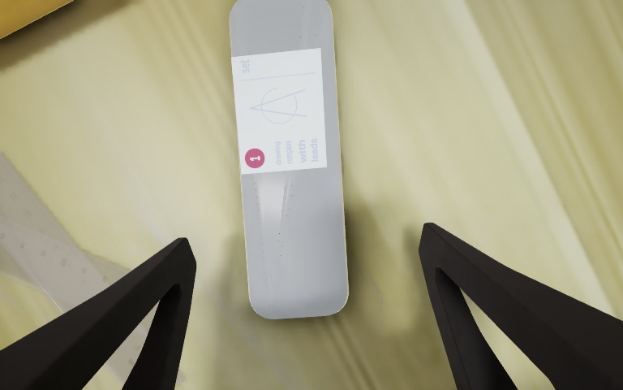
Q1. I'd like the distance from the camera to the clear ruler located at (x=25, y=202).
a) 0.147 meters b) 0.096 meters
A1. a

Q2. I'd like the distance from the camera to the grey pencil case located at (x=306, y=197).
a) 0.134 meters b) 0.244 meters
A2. a

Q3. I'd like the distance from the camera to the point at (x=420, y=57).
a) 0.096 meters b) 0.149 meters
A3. b

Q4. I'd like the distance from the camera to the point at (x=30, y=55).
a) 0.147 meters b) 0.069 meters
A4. a

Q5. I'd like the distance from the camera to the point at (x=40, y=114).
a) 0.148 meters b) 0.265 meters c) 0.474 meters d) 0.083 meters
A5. a

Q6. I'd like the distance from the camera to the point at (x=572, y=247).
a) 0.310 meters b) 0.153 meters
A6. b

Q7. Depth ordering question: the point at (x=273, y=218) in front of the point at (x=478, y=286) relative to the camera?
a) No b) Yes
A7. a

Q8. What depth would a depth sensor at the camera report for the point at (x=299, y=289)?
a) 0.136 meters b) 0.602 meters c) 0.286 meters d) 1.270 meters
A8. a

